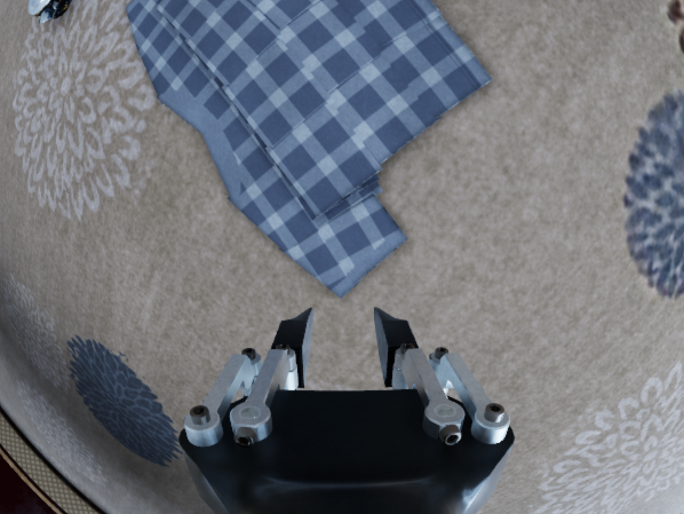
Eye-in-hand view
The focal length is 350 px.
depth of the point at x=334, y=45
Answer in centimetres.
27.8 cm
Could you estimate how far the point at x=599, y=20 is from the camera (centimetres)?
21.5 cm
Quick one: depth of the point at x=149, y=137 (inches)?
14.0 in
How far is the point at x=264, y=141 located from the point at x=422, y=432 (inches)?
11.8 in
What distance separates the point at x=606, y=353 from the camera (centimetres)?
32.3 cm
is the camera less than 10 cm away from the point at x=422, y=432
yes
